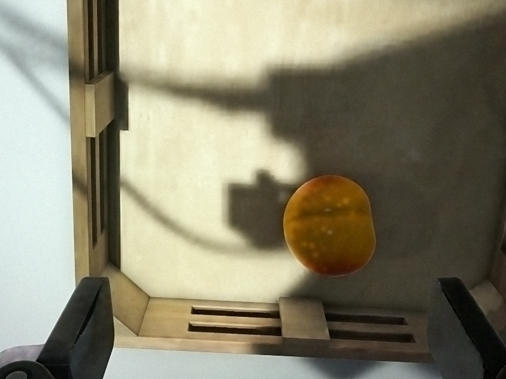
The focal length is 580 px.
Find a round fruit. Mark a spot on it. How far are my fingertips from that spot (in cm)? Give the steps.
Where the fingertips would meet: pixel (268, 280), depth: about 17.0 cm
Round fruit: pixel (335, 214), depth: about 33.4 cm
Forward = object depth - fingertip depth = 33.4 - 17.0 = 16.4 cm
Right of the fingertips: about 4.3 cm
Down from the fingertips: about -0.4 cm
Total distance = sqrt(forward^2 + right^2 + down^2) = sqrt(16.4^2 + 4.3^2 + (-0.4)^2) = 17.0 cm
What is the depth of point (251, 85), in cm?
36.6
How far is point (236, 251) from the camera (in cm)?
40.0
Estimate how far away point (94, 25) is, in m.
0.33
